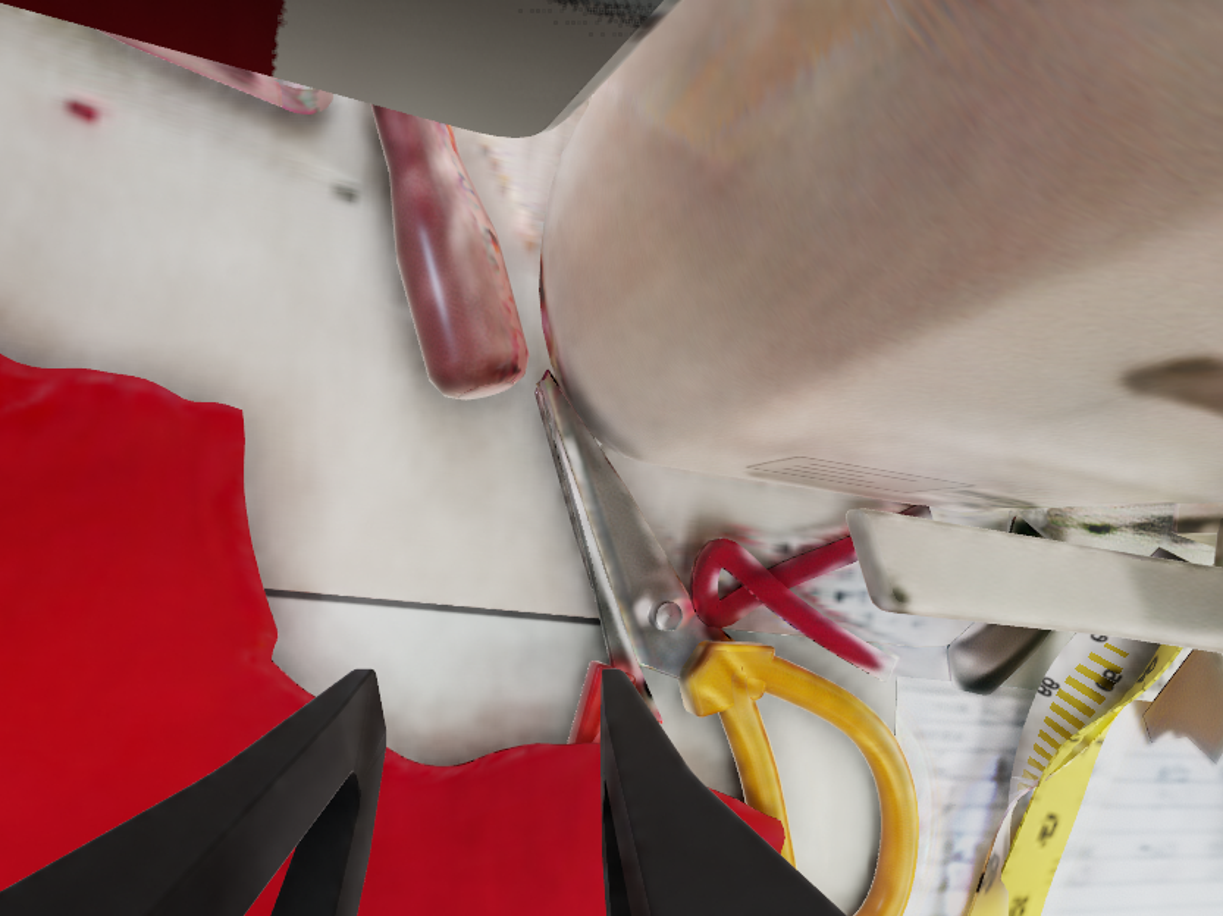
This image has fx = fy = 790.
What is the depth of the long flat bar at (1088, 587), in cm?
12.9
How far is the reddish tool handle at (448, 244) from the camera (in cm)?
16.0
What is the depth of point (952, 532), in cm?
12.2
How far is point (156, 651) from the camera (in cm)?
14.3
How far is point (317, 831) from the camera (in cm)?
10.1
